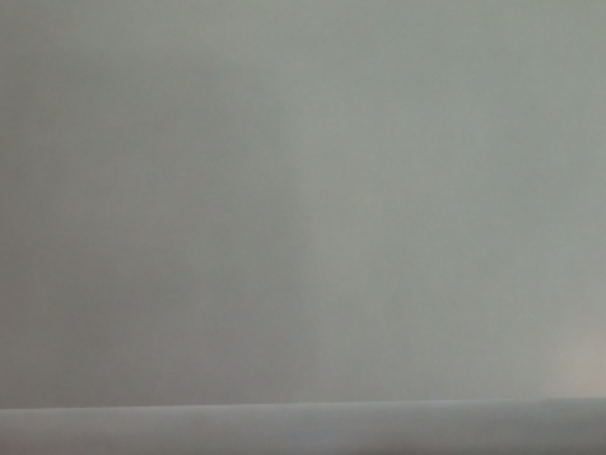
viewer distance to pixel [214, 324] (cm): 14.9
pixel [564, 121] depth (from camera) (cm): 15.2
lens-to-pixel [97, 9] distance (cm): 14.7
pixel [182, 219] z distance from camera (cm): 14.8
